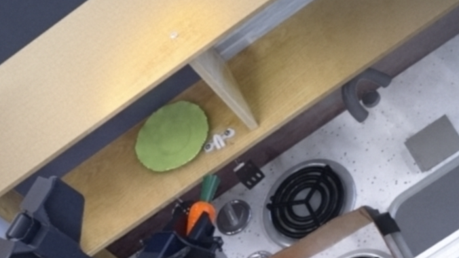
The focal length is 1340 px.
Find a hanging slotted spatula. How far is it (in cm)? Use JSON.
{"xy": [241, 172], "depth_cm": 179.6}
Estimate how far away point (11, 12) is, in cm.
329.2
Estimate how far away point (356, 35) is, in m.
1.568
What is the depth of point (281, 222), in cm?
181.4
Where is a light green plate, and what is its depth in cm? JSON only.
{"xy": [172, 127], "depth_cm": 165.2}
